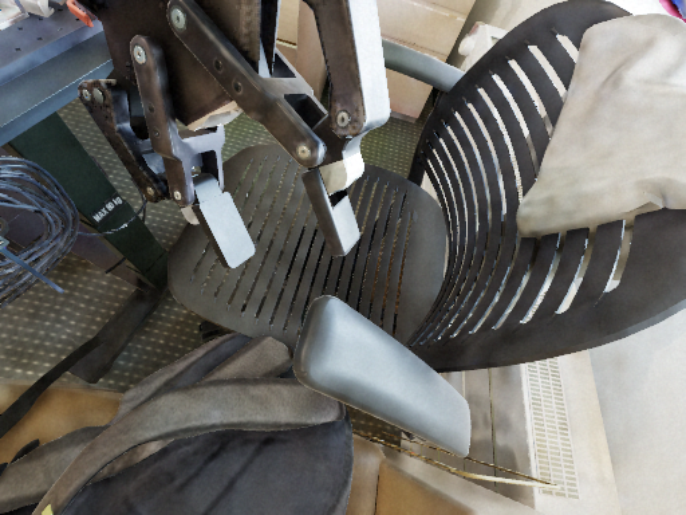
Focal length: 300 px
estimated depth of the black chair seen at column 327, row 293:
58.3 centimetres
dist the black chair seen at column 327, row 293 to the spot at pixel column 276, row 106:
49.4 centimetres
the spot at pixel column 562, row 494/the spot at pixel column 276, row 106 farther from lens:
the spot at pixel column 562, row 494
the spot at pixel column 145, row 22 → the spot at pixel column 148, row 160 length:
6.7 centimetres
